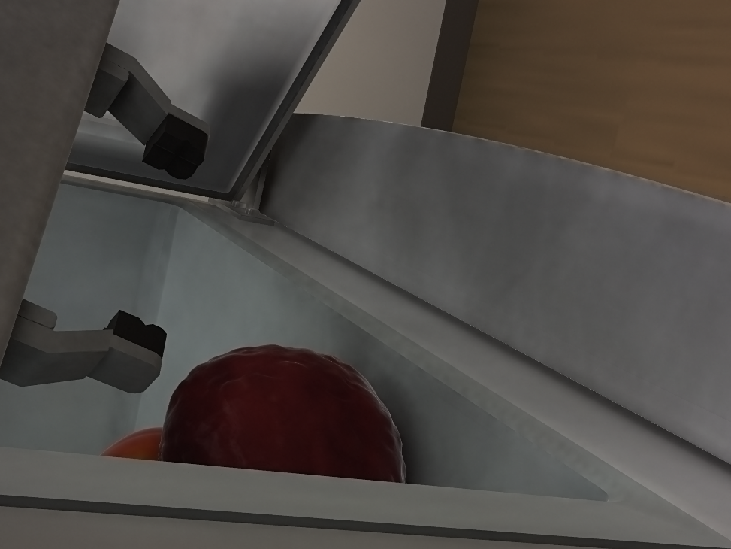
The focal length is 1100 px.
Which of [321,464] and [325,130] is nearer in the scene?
[321,464]

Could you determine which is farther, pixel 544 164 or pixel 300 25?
pixel 300 25

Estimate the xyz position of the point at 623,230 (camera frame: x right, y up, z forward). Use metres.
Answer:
(0.078, 0.013, 0.337)

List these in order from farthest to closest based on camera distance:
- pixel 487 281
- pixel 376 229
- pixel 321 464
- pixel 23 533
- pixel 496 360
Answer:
pixel 376 229 > pixel 487 281 > pixel 496 360 > pixel 321 464 > pixel 23 533

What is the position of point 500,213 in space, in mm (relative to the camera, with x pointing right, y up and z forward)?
(49, 22, 403)

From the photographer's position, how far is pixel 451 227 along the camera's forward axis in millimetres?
434

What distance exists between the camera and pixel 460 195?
43.2cm

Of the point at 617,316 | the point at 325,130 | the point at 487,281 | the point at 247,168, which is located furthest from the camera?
the point at 247,168

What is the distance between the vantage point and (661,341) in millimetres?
314

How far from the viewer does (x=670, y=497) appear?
0.803ft

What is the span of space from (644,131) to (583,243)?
5.710 ft

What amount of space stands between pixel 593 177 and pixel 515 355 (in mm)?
67

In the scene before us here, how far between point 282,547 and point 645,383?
0.18 meters

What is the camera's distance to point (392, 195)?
0.49 m

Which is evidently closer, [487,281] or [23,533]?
[23,533]

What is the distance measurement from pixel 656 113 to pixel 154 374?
1798mm

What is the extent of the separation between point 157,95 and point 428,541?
0.24m

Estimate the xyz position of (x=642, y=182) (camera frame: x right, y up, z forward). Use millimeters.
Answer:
(83, 27, 333)

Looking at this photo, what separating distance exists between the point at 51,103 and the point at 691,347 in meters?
0.20

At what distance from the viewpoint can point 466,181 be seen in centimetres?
43.0

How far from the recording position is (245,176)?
631 millimetres

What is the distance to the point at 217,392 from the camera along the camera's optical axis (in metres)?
0.31

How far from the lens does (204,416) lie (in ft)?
1.00
